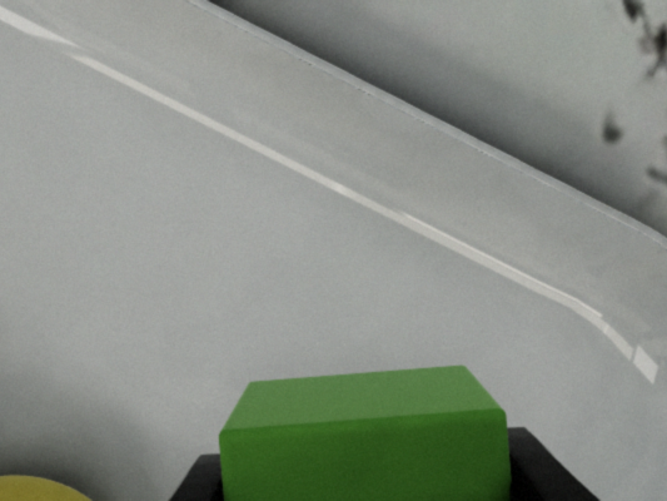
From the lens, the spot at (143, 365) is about 7.7 in away.
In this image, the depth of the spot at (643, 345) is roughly 7.5 in.
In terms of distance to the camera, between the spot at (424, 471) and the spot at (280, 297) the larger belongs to the spot at (280, 297).
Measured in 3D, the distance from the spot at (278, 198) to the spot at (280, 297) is 0.8 in.
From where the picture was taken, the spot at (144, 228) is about 7.6 in away.
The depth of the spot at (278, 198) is 7.5 in.
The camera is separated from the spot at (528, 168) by 6.9 in.
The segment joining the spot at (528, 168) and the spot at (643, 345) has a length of 1.9 in.
